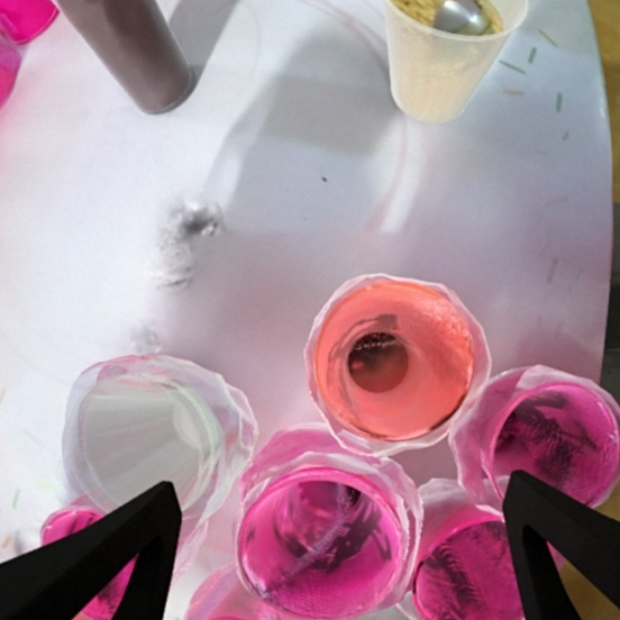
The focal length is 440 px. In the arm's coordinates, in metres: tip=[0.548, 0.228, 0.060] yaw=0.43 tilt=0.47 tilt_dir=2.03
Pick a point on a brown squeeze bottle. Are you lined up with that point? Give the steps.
Brown squeeze bottle: at (139, 44)
Going straight down, the gripper lands at: (343, 422)
Offset right in the image ≈ -0.146 m
Offset up in the image ≈ 0.260 m
Image right, in the arm's axes = (cos(yaw), sin(yaw)) = (cos(0.43), sin(0.43)) = (0.909, 0.417)
Image up, in the arm's axes = (-sin(yaw), cos(yaw)) = (-0.417, 0.909)
Move = offset right × image right + offset up × image up = -0.146 × (0.909, 0.417) + 0.260 × (-0.417, 0.909) = (-0.241, 0.175) m
New position = tip + move = (0.548, 0.228) + (-0.241, 0.175) = (0.307, 0.403) m
Distance to move = √((-0.241)² + 0.175²) = 0.298 m
Lined up (within 0.02 m)? 0.298 ≥ 0.02, so no
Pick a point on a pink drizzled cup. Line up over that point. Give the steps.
Pink drizzled cup: at (348, 565)
Going straight down, the gripper lands at: (343, 422)
Offset right in the image ≈ 0.004 m
Offset up in the image ≈ -0.078 m
Image right, in the arm's axes = (cos(yaw), sin(yaw)) = (cos(0.43), sin(0.43)) = (0.909, 0.417)
Image up, in the arm's axes = (-sin(yaw), cos(yaw)) = (-0.417, 0.909)
Move = offset right × image right + offset up × image up = 0.004 × (0.909, 0.417) + (-0.078) × (-0.417, 0.909) = (0.036, -0.069) m
New position = tip + move = (0.548, 0.228) + (0.036, -0.069) = (0.584, 0.159) m
Distance to move = √(0.036² + (-0.069)²) = 0.078 m
Lined up already (within 0.02 m)? 0.078 ≥ 0.02, so no
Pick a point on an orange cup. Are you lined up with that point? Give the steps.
Orange cup: at (415, 371)
Going straight down, the gripper lands at: (343, 422)
Offset right in the image ≈ 0.048 m
Offset up in the image ≈ 0.028 m
Image right, in the arm's axes = (cos(yaw), sin(yaw)) = (cos(0.43), sin(0.43)) = (0.909, 0.417)
Image up, in the arm's axes = (-sin(yaw), cos(yaw)) = (-0.417, 0.909)
Move = offset right × image right + offset up × image up = 0.048 × (0.909, 0.417) + 0.028 × (-0.417, 0.909) = (0.032, 0.045) m
New position = tip + move = (0.548, 0.228) + (0.032, 0.045) = (0.580, 0.273) m
Distance to move = √(0.032² + 0.045²) = 0.055 m
Lined up (within 0.02 m)? 0.055 ≥ 0.02, so no
